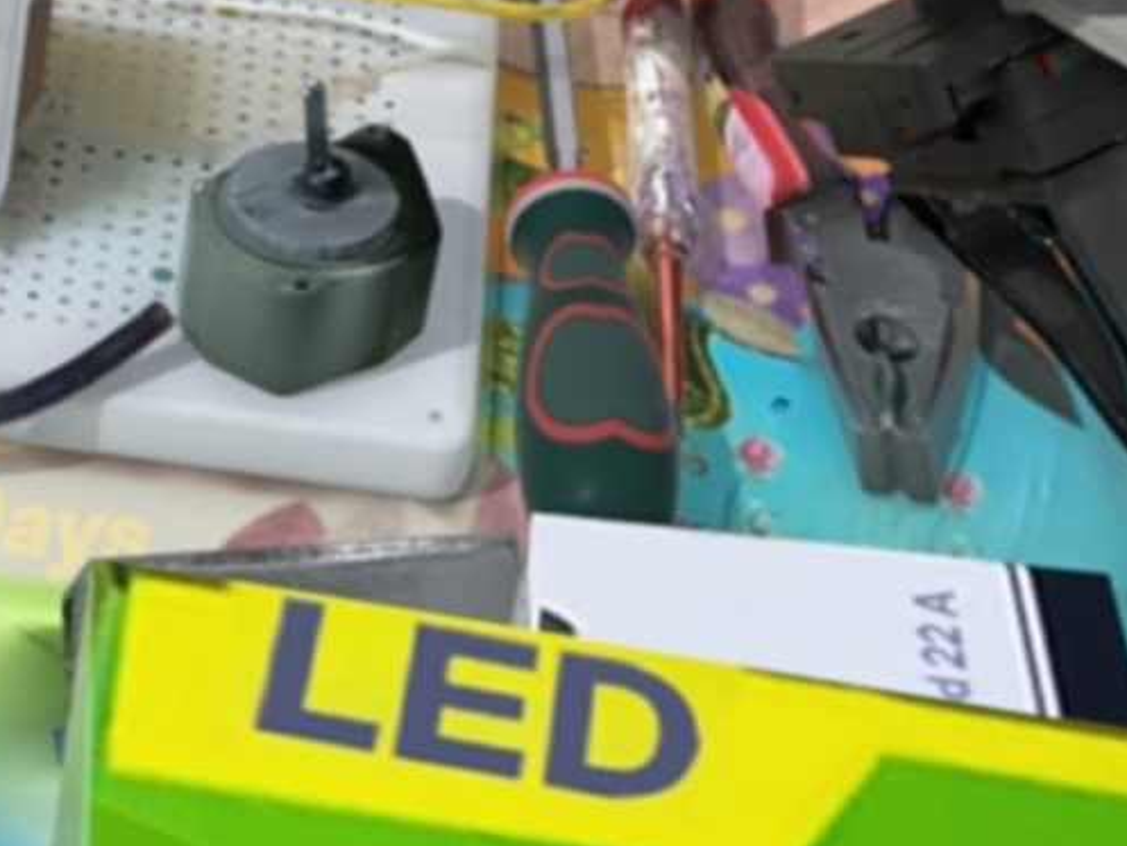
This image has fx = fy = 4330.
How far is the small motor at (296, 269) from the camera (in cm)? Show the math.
Physical size ≈ 5.8 cm
Edge pixels: (202, 357), (418, 158)
Size in the image = sqrt((418 - 202)^2 + (357 - 158)^2) = 294 px
Distance = focal length * physical size / size in the image = 4330 * 5.8 / 294 = 85.4 cm
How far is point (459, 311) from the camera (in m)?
0.830
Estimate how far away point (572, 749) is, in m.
0.518
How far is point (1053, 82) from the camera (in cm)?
77.5
